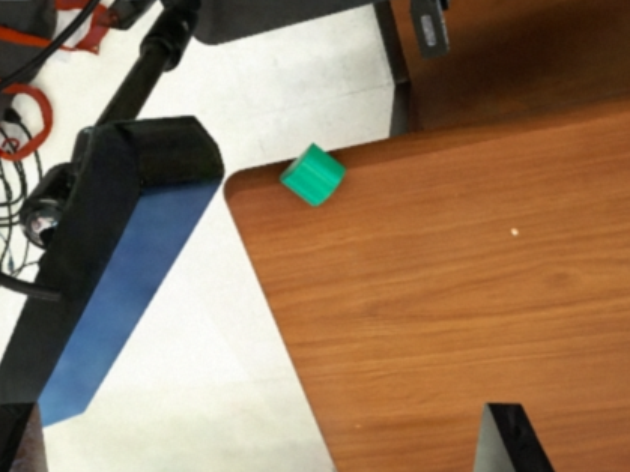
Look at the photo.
| lens-to-point 83,224 distance | 25.5 cm. |
| which farther point 268,263 or point 75,250 | Point 268,263. |
| point 136,199 depth (from camera) | 23.1 cm. |
| closer: point 487,424 or point 435,239 | Point 487,424. |
